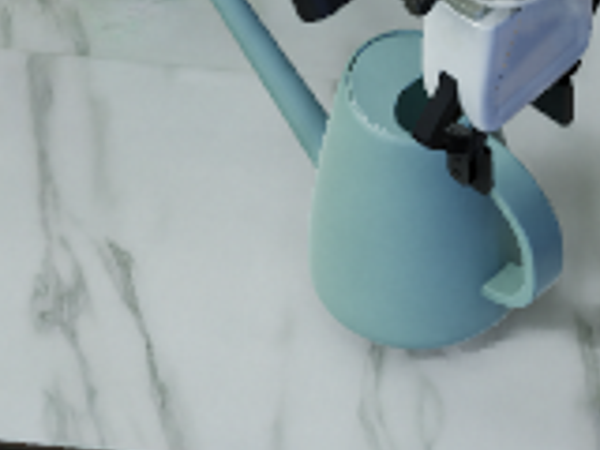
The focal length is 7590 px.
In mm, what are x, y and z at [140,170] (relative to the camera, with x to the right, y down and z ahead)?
(-100, -34, 4747)

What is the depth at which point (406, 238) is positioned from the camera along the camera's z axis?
456.6cm

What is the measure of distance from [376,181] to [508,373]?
0.547 ft

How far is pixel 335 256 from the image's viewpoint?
15.113ft

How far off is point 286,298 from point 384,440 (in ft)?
0.417

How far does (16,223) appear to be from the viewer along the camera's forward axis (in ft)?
15.500

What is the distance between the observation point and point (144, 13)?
15.840 ft

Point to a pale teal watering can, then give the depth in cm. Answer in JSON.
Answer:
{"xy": [470, 264], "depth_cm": 459.0}

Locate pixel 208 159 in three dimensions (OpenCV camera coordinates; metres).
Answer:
(-0.057, -0.041, 4.750)

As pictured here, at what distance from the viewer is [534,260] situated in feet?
14.893

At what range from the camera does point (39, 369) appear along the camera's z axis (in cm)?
465.1

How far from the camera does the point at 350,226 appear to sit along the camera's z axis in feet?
15.024

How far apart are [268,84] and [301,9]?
27.2 centimetres

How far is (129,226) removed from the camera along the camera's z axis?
4718mm
